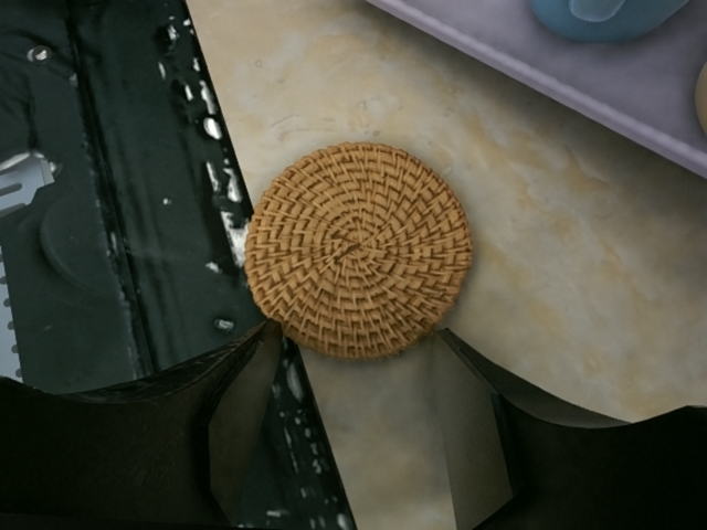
Input: Work out how far the gripper fingertips are from pixel column 62, row 98. No need to be exact.
Output: ~18 cm
Input: Is the gripper to the left of pixel column 147, row 283 in the image? Return a boolean.
Output: False
Input: What side-to-side motion aligns the claw with pixel column 549, row 131? No need to be exact.
Output: Right: 9 cm
